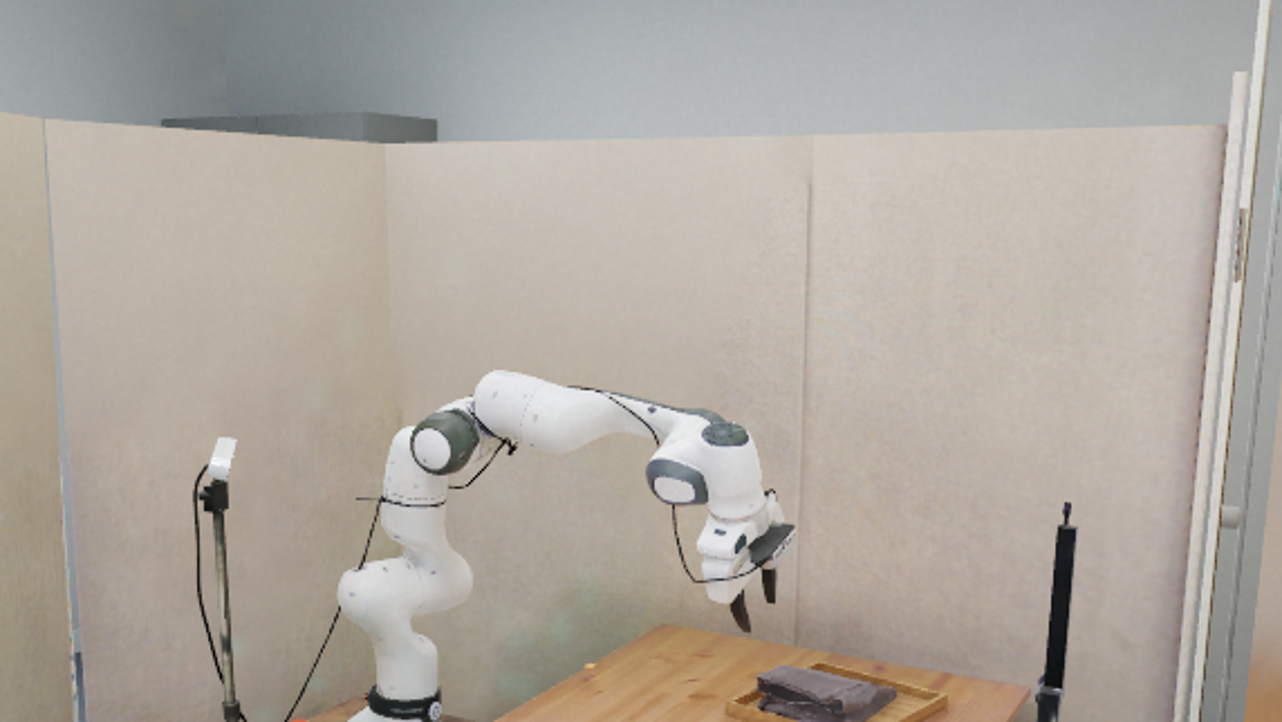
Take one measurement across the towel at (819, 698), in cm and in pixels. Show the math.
True size ≈ 20.5 cm
Endpoints: (757, 685), (878, 712)
Apparent size = √((878 − 757)² + (712 − 685)²) = 124 px
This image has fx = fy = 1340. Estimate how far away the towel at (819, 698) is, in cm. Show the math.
Depth = focal length × true size ÷ apparent size = 1340 × 20.5 ÷ 124 = 221.5 cm
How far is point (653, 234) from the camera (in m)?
2.671
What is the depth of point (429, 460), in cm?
217.8
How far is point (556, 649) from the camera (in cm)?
293.2
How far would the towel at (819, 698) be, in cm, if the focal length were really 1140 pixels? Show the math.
Depth = focal length × true size ÷ apparent size = 1140 × 20.5 ÷ 124 = 188.5 cm
